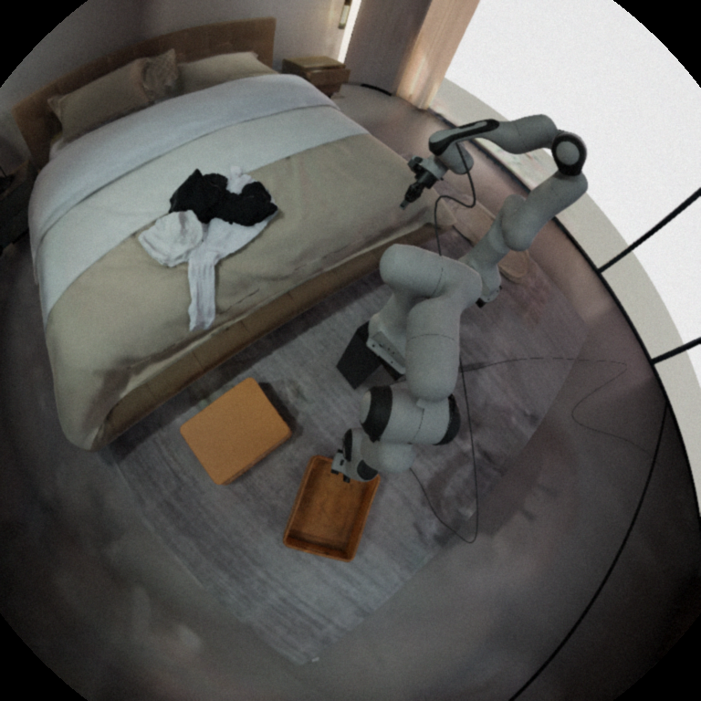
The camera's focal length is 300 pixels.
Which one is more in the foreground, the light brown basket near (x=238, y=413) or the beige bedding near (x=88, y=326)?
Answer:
The beige bedding
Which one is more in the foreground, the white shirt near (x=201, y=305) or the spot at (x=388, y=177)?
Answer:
The white shirt near (x=201, y=305)
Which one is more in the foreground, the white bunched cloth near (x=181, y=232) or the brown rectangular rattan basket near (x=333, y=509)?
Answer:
The white bunched cloth
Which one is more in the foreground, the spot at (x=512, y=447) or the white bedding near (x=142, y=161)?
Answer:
The white bedding near (x=142, y=161)
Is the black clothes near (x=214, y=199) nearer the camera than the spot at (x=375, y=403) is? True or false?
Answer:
False
